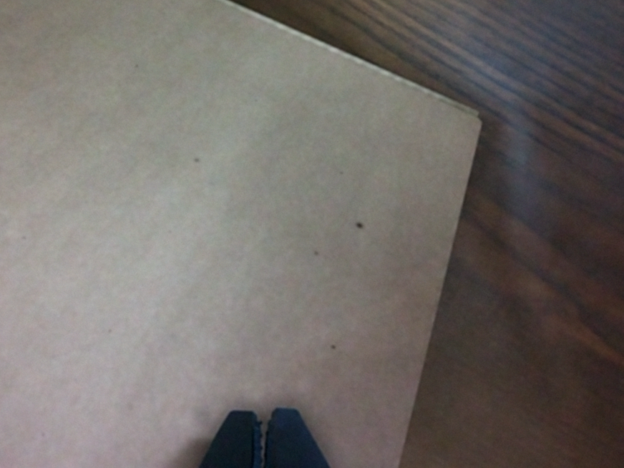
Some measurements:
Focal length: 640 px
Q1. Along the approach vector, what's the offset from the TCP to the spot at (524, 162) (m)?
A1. For the fingertips to be even with the spot at (524, 162), the arm must advance 0.190 metres.

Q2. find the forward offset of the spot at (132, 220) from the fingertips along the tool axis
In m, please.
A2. Along the tool axis, the spot at (132, 220) sits beyond the tool tip by 0.041 metres.

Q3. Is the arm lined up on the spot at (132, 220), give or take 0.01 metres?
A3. no

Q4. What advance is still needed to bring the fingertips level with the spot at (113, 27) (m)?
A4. To be level with the spot at (113, 27), the gripper must still advance 0.096 metres.

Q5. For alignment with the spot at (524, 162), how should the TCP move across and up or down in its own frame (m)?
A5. In the tool frame, pointing the fingers straight at the spot at (524, 162) calls for a shift of 0.115 metres right and 0.024 metres down.

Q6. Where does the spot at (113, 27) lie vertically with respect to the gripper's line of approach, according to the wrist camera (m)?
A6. Looking through the wrist camera, the vertical separation between the gripper's forward line and the spot at (113, 27) is 0.046 metres up.

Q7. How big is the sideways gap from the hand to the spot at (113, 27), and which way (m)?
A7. I need to move sideways to line up with the spot at (113, 27), and the move is 0.038 metres left.

